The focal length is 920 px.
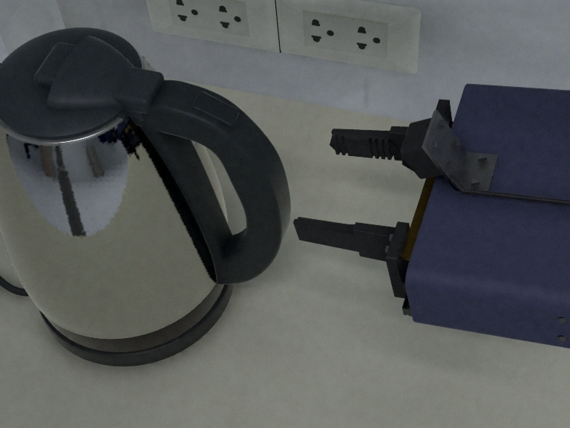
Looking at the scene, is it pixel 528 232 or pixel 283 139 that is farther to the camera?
pixel 283 139

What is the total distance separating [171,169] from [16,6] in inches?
11.62

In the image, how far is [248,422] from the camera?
654mm

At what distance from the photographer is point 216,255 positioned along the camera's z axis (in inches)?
25.11

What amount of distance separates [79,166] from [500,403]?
13.29 inches

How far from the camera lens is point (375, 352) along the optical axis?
68.1cm

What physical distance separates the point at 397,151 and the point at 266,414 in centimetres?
22.2

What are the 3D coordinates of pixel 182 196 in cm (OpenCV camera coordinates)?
(-6.6, -1.1, 59.1)

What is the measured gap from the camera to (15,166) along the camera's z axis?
21.49 inches

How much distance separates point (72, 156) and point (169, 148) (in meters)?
0.06

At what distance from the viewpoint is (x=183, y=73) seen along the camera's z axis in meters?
0.86

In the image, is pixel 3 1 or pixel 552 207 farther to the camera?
pixel 3 1

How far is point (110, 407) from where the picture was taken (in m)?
0.67

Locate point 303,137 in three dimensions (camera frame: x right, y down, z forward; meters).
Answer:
(0.017, -0.068, 0.815)

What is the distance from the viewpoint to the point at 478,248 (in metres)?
0.47

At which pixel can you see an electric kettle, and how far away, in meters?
(142, 279), 0.602 meters

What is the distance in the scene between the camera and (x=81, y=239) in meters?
0.57

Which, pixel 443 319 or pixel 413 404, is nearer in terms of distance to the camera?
pixel 443 319
